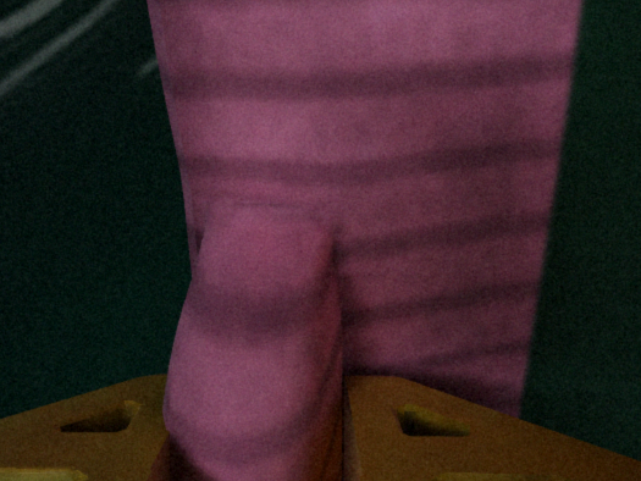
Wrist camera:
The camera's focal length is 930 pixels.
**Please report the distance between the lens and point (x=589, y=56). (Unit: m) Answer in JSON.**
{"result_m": 0.071}

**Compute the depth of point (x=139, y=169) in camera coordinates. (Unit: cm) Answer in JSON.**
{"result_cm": 18.9}

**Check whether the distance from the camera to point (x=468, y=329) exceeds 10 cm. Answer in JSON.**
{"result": false}

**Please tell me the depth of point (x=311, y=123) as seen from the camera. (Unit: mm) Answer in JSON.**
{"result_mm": 70}

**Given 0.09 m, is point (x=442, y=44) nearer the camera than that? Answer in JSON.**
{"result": true}

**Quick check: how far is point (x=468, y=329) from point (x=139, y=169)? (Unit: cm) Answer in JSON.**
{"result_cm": 11.9}

